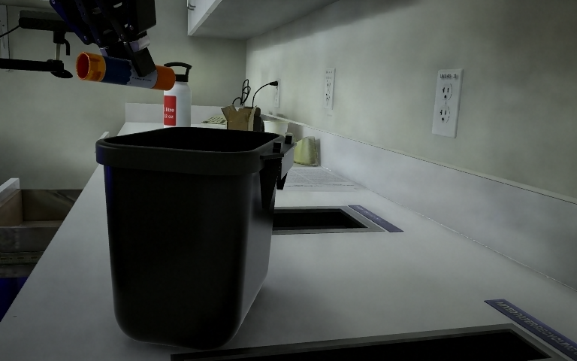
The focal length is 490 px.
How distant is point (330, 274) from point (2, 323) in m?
0.336

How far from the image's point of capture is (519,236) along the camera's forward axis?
25.71 inches

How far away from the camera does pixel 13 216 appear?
3.848ft

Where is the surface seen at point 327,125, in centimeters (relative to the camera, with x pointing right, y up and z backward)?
(11.6, 16.2, -144.2)

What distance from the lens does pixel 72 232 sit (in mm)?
690

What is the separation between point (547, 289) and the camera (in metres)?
0.568

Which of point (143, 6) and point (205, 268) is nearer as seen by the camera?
point (205, 268)

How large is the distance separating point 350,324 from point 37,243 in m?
0.736

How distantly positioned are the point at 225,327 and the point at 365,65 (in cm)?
92.6

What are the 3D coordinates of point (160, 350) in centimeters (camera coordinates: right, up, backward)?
(-10.4, -13.7, -39.7)

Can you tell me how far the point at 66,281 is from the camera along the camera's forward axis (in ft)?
1.711

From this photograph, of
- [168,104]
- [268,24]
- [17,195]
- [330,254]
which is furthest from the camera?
[268,24]

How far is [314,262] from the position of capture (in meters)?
0.616

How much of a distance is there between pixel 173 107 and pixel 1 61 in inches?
23.84

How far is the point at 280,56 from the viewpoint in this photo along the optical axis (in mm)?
1966

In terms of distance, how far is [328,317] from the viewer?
470 mm

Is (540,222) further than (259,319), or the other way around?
(540,222)
